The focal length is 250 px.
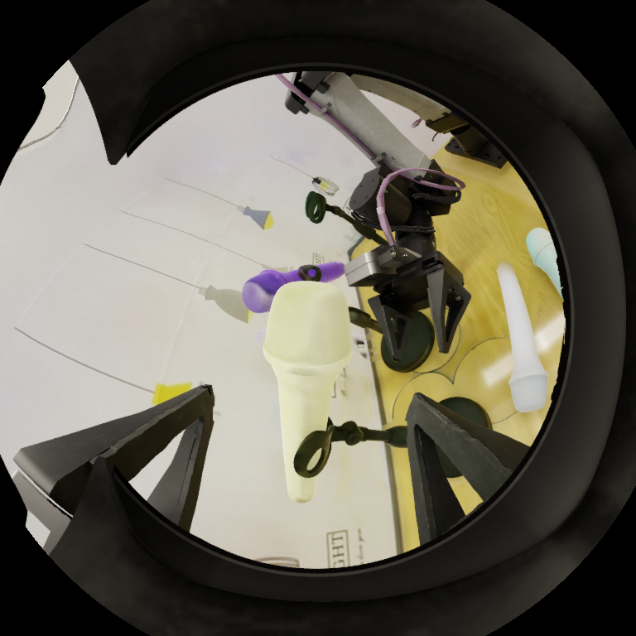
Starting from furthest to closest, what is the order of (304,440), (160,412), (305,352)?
(304,440) > (305,352) > (160,412)

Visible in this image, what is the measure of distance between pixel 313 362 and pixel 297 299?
0.103ft

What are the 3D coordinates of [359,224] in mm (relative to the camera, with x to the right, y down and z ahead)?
(77, -172, 428)

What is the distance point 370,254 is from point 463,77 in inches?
8.91

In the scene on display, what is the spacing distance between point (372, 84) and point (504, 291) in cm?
35.3

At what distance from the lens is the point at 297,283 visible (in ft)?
0.441

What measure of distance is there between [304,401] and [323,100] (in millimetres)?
320

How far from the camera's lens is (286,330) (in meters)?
0.118

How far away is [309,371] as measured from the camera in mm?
120

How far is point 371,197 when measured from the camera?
253 mm

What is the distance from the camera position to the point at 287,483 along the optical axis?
0.187m

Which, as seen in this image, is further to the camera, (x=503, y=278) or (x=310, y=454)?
(x=503, y=278)

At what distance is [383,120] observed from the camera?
0.242 m

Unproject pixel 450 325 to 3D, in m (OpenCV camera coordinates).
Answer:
(0.141, 0.008, 0.239)

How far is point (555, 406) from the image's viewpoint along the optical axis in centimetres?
1.0

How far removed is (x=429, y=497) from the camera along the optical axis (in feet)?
0.220

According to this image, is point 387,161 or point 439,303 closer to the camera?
point 439,303
